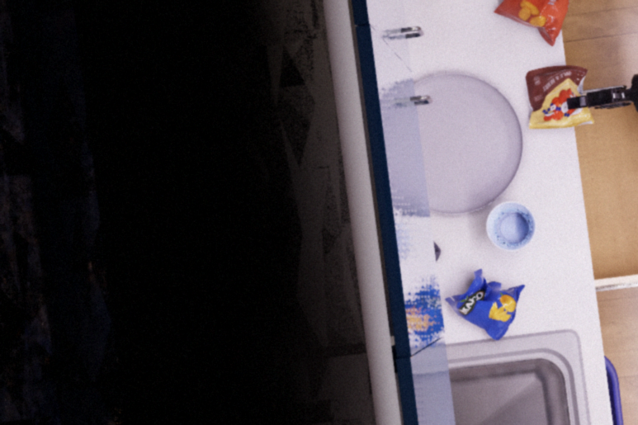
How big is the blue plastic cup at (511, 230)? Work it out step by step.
Real size ≈ 9.2 cm
Endpoints: (511, 201), (511, 251)
Size in the image = 251 − 201 = 50 px
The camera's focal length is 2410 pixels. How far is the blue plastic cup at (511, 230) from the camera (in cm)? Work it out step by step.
Depth = focal length × real size / size in the image = 2410 × 9.2 / 50 = 443.4 cm
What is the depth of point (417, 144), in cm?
383.8
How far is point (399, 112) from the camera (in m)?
3.509
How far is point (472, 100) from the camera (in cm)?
451.4
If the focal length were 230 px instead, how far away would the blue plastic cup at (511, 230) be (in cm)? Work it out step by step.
Depth = focal length × real size / size in the image = 230 × 9.2 / 50 = 42.3 cm
